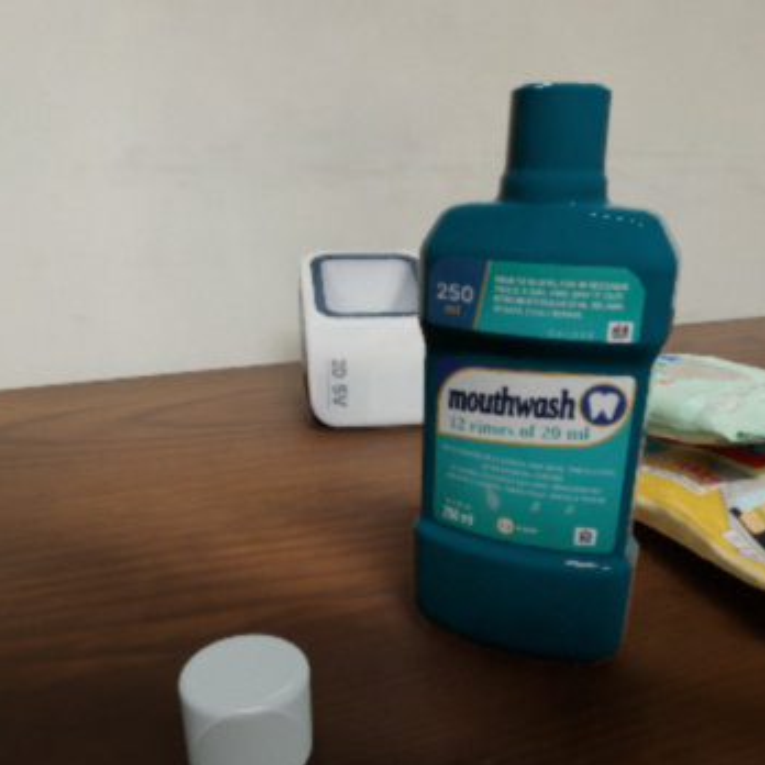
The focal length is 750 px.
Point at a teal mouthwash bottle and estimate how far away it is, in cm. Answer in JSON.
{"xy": [524, 440], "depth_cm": 21.4}
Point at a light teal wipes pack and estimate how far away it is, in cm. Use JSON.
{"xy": [724, 407], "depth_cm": 29.1}
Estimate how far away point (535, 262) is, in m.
0.193
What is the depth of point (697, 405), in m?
0.300
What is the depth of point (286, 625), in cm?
25.9
